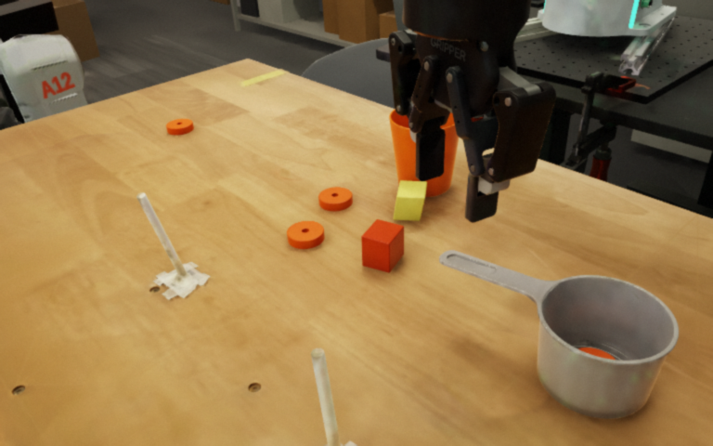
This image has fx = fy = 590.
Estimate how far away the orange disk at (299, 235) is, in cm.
59.0
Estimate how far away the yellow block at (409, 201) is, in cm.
63.5
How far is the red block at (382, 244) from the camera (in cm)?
54.2
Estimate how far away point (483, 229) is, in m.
0.589
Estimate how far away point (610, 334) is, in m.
0.440
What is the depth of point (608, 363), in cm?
35.7
